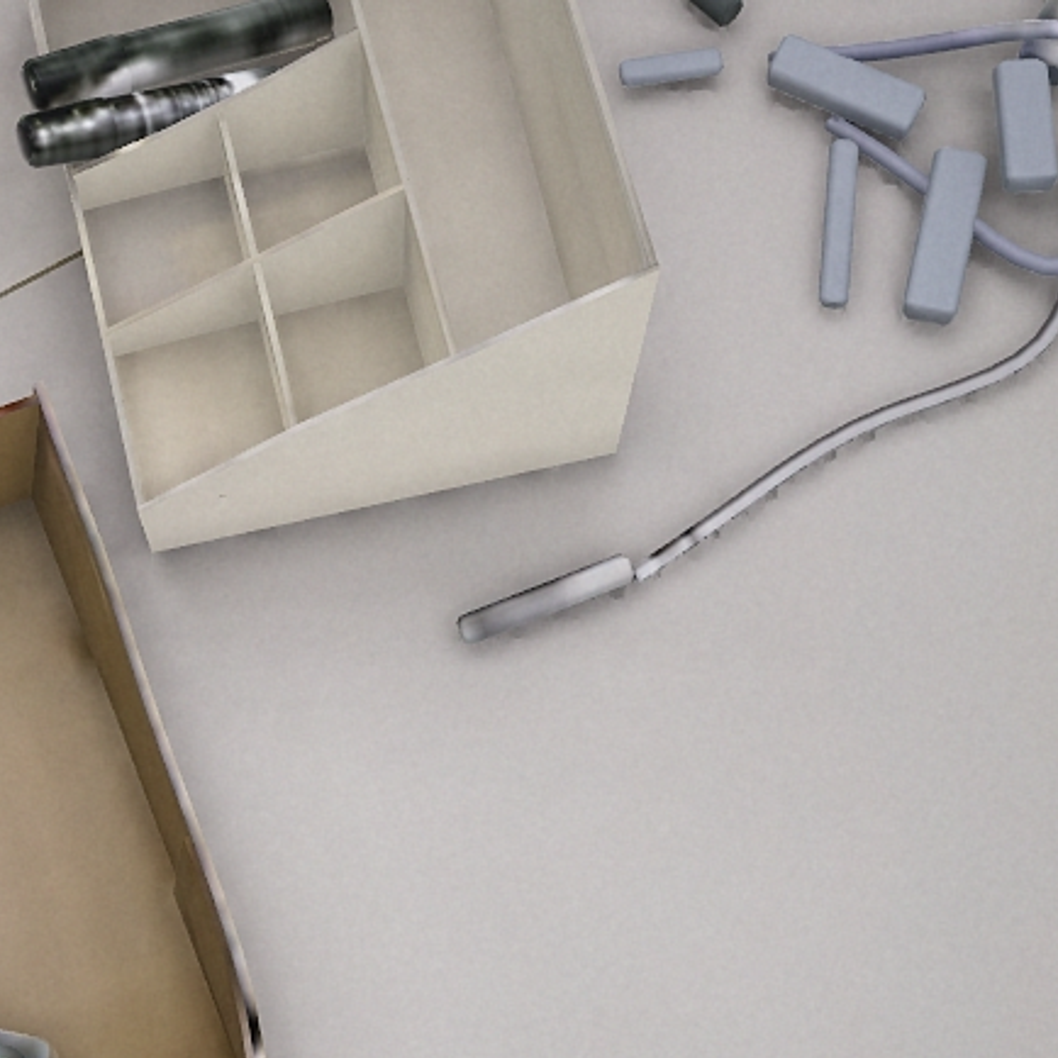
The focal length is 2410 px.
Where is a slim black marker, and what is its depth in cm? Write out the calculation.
Position in the image: (249, 40)
Opposite edges: (22, 86), (331, 14)
Span in the image = sqrt((331 - 22)**2 + (86 - 14)**2) = 317 px
Real span ~ 10.5 cm
Distance = focal length * real span / span in the image = 2410 * 10.5 / 317 = 79.8 cm
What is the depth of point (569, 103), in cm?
73.4
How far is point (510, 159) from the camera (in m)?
0.820
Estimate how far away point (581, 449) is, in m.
0.780
